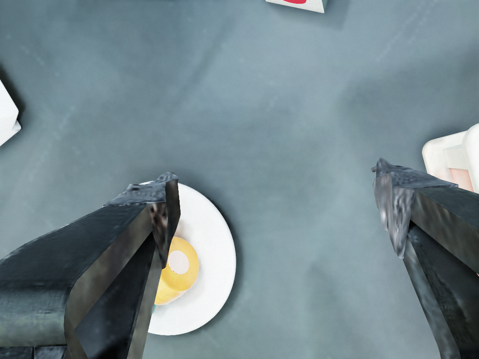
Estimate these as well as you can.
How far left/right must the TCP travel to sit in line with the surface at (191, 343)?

4.3 cm left

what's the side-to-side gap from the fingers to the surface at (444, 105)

10.5 cm right

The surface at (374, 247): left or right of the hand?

right

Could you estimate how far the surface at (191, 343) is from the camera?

approximately 30.0 cm

